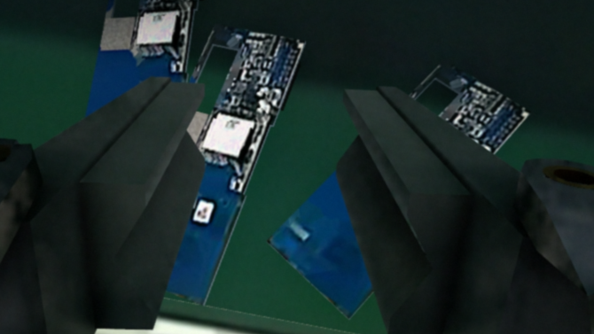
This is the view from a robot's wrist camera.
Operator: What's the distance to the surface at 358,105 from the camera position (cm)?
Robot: 9.6
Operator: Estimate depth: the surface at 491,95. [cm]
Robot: 18.0
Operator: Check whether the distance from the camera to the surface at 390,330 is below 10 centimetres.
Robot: Yes.
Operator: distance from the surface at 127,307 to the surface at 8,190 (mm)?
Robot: 28
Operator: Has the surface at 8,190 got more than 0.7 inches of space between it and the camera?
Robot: Yes.
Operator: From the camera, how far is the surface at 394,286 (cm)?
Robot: 6.8
